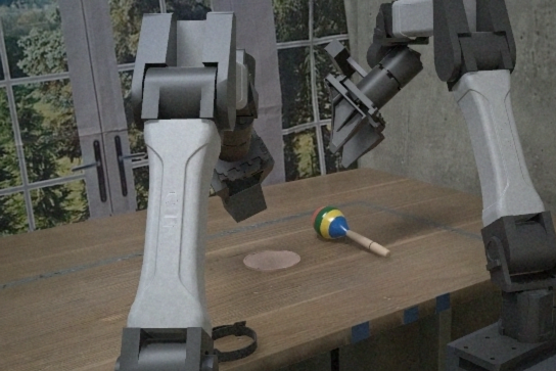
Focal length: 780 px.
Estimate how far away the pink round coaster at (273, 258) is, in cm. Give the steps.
Physical size ≈ 9.5 cm
Opposite edges: (243, 261), (300, 261)
Size in pixels = 300 - 243 = 57 px
Depth = focal length * physical size / size in pixels = 780 * 9.5 / 57 = 130.0 cm
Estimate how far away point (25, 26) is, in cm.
140.2
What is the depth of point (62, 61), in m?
1.460
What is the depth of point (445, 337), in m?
1.754
